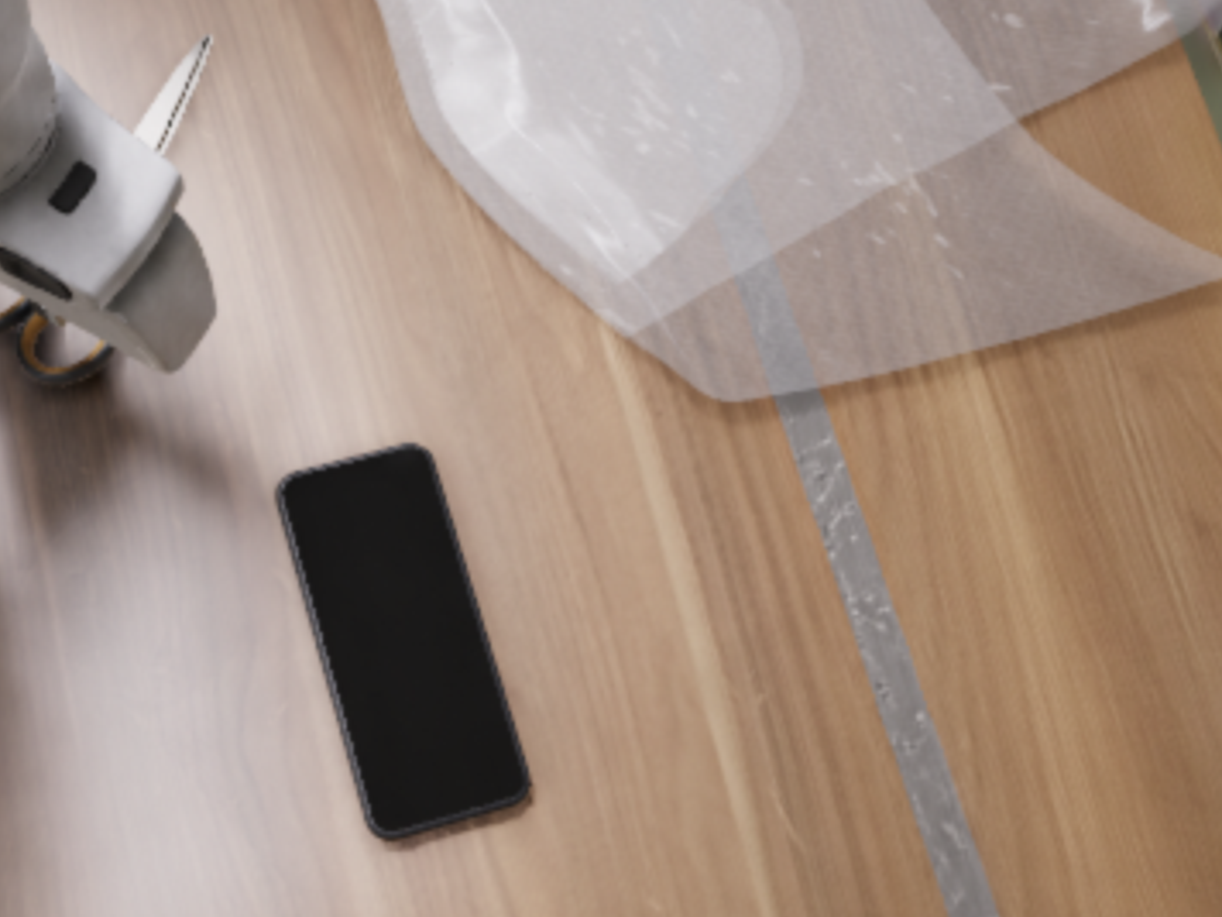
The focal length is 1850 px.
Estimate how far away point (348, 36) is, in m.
0.930
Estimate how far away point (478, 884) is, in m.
0.816
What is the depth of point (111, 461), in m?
0.858
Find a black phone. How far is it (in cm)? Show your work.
Position in the image: (406, 746)
Edges: (350, 456), (454, 823)
Size in the image = sqrt((454 - 350)^2 + (823 - 456)^2) = 381 px
True size: about 17.6 cm
Distance from the camera = focal length * true size / size in the image = 1850 * 17.6 / 381 = 85.5 cm
